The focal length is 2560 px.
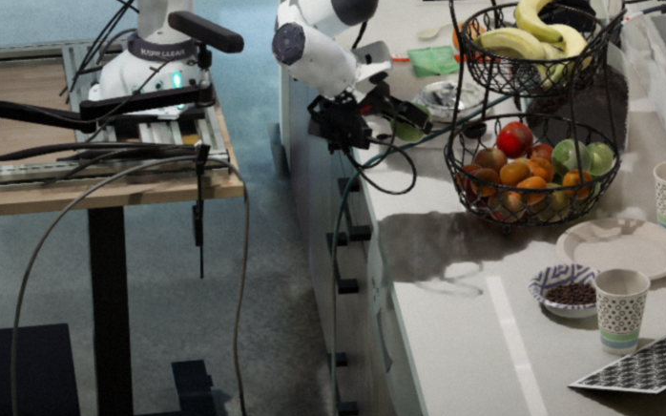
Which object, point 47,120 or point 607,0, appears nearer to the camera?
point 47,120

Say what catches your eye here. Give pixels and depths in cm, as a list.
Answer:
- red apple [518,144]: 461.4 cm
- paper cup [625,301]: 406.9 cm
- checkerboard sheet [655,364]: 403.2 cm
- single banana [536,26]: 442.1 cm

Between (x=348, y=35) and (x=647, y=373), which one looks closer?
(x=647, y=373)

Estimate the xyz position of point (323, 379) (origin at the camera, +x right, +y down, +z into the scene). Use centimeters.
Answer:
(-2.0, 38.0, 568.4)

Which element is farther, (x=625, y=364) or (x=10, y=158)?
(x=10, y=158)

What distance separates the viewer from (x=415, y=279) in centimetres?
435.2

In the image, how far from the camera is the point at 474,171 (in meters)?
4.525

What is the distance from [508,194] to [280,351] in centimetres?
143.7

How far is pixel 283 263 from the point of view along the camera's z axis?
614.1 centimetres

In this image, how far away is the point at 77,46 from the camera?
203.80 inches

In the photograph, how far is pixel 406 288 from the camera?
4.324 meters

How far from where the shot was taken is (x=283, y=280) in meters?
6.069

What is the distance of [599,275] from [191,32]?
80.6 cm

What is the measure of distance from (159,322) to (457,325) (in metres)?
1.795

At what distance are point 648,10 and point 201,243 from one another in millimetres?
925

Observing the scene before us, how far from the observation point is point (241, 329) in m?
5.873

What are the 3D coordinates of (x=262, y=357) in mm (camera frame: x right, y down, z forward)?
(-158, 336, 5767)

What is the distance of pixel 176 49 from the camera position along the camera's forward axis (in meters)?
4.842
